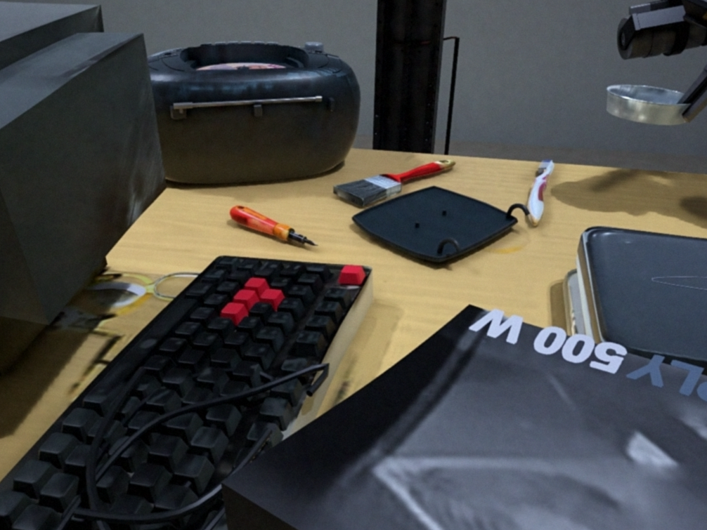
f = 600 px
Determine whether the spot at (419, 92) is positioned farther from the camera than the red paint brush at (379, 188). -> yes
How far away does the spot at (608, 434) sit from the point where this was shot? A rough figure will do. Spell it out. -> twenty-one centimetres
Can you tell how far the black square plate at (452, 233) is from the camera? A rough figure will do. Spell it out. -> sixty centimetres
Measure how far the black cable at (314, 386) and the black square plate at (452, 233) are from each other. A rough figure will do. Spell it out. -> thirty-one centimetres
